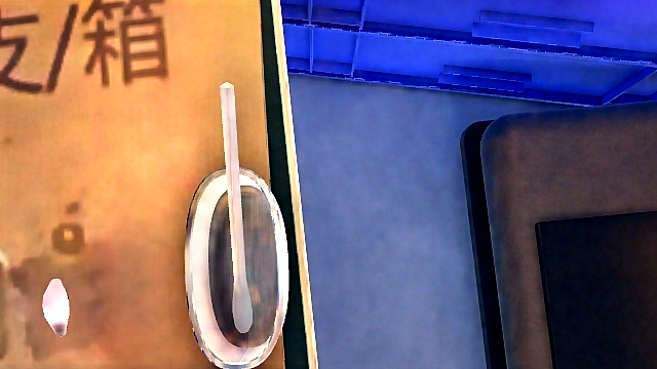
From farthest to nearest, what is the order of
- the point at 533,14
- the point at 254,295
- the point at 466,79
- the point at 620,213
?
the point at 466,79 → the point at 620,213 → the point at 533,14 → the point at 254,295

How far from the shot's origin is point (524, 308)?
2.535 ft

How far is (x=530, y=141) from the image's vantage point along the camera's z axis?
0.785 metres

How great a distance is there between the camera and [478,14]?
73.8cm

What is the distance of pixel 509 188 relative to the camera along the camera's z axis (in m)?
0.786

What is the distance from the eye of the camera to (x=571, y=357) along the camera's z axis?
2.468 ft

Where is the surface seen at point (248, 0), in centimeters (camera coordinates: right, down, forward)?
(-2.4, -5.5, 19.7)

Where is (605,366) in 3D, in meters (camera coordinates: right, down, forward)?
(0.312, 0.206, 0.752)

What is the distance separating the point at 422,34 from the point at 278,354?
65.5 cm

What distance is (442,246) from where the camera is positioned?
0.974 meters

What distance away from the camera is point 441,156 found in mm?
988

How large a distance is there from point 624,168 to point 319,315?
1.485 feet

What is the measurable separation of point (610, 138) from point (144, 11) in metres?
0.706

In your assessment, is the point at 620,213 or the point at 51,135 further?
the point at 620,213

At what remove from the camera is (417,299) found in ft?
3.168

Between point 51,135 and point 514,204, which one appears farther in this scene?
point 514,204

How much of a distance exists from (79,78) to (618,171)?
720 mm
